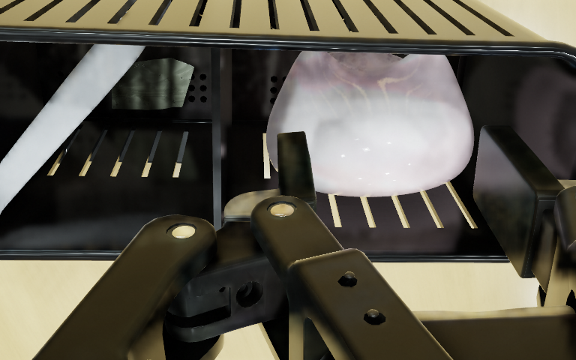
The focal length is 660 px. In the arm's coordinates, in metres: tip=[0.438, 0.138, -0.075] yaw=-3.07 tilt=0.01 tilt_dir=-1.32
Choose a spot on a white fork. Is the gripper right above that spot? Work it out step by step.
White fork: at (90, 82)
Where the gripper would land: (381, 139)
Offset right in the image ≈ -0.086 m
Offset up in the image ≈ 0.007 m
Image right, in the arm's axes = (cos(yaw), sin(yaw)) = (cos(-3.07), sin(-3.07)) = (-0.997, -0.072)
Image up, in the arm's axes = (-sin(yaw), cos(yaw)) = (0.072, -0.997)
Move = offset right × image right + offset up × image up = -0.086 × (-0.997, -0.072) + 0.007 × (0.072, -0.997) = (0.086, -0.001) m
Goal = tip + move = (0.438, 0.138) + (0.086, -0.001) = (0.524, 0.137) m
Distance to move = √(0.086² + (-0.001)²) = 0.086 m
Lined up (within 0.02 m)? 0.086 ≥ 0.02, so no
